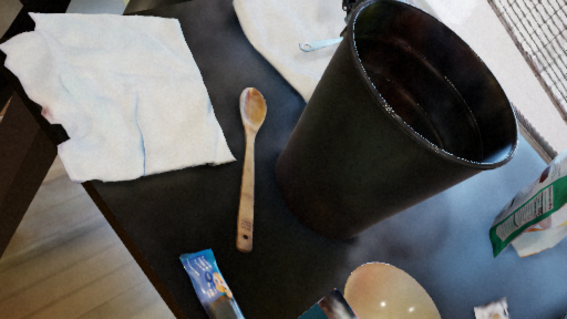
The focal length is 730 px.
Query: Quick one: depth of the wooden spoon near (255, 103) (m)?
Result: The camera is 1.142 meters from the wooden spoon near (255, 103).
Query: Is point (433, 106) nearer to the point the photo was taken from than point (322, 300)? (Y/N)
Result: N.
Query: Estimate the distance between the camera and the black trash bin near (411, 103). Use m.
Result: Around 1.099 meters.
Query: What's the z-distance of the snack pouch near (523, 204) from the camera (m)?
Result: Around 1.232 meters.
Query: Quick one: depth of the towel near (79, 60) (m)?
Result: It's roughly 0.956 meters from the lens.
Query: How far back from the lens is point (432, 160) (m)?
Result: That's 0.866 meters.
Query: Kindly provide the distance between the blue snack bar near (203, 283) and the snack pouch near (523, 204). Use m.
Result: Straight line: 0.613 meters.
Query: What distance separates the black trash bin near (411, 103) from the wooden spoon near (255, 103) (m)?
Result: ~0.240 meters
